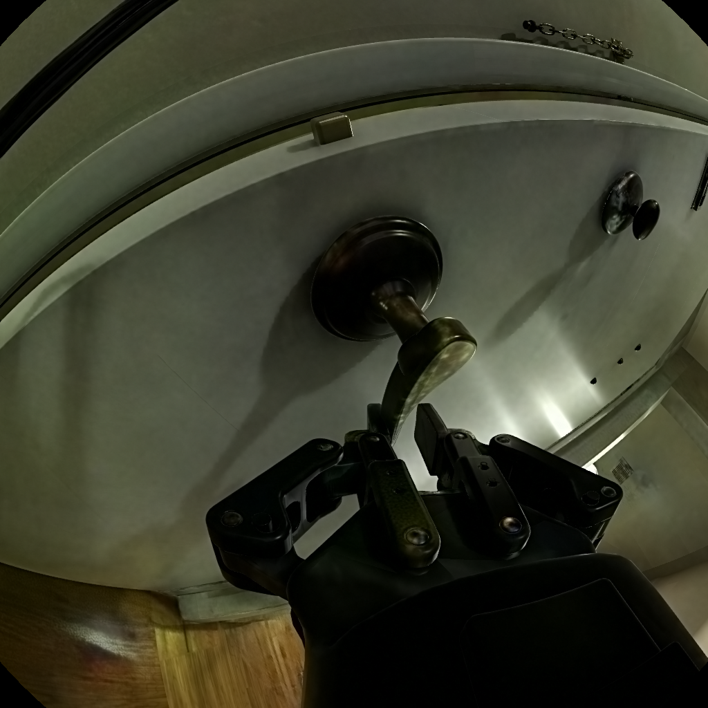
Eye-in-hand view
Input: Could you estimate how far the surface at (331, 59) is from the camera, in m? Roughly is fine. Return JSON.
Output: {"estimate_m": 0.15}
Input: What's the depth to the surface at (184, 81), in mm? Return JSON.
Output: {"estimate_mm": 146}
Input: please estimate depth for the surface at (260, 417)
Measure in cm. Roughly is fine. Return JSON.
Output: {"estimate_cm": 20}
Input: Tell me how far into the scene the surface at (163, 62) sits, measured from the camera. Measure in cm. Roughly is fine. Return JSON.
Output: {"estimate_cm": 13}
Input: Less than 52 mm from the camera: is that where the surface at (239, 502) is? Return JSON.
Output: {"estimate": false}
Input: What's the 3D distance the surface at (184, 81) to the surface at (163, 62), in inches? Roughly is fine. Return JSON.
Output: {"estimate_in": 1}
